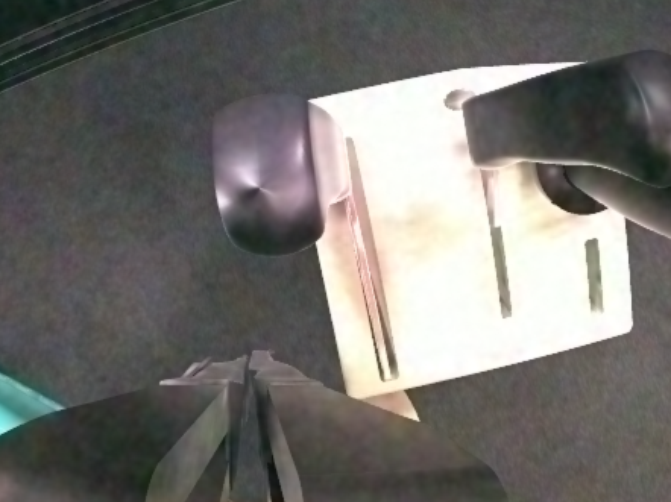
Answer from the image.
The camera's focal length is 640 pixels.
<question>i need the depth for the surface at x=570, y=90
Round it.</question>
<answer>Maybe 8cm.</answer>
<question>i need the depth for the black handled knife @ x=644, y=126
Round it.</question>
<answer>Maybe 7cm.</answer>
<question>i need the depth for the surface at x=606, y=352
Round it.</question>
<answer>Maybe 24cm.</answer>
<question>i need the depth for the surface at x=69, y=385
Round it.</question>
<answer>Maybe 25cm.</answer>
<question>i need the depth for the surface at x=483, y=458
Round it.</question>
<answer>Maybe 23cm.</answer>
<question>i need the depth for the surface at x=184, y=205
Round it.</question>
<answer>Maybe 27cm.</answer>
